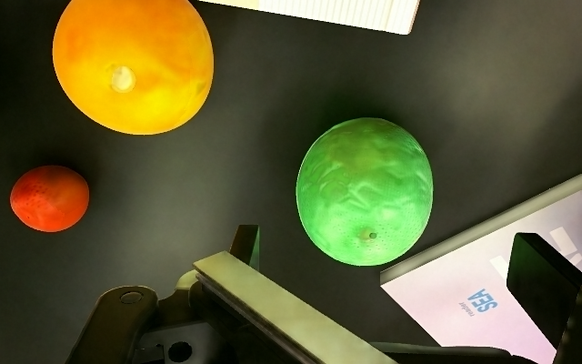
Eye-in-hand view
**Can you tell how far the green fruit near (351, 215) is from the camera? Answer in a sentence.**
The camera is 22.3 centimetres from the green fruit near (351, 215).

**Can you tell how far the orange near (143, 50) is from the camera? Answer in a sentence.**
The camera is 19.6 centimetres from the orange near (143, 50).

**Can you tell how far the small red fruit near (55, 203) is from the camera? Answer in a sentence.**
The camera is 27.4 centimetres from the small red fruit near (55, 203).

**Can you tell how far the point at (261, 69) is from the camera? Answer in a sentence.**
The camera is 25.3 centimetres from the point at (261, 69).

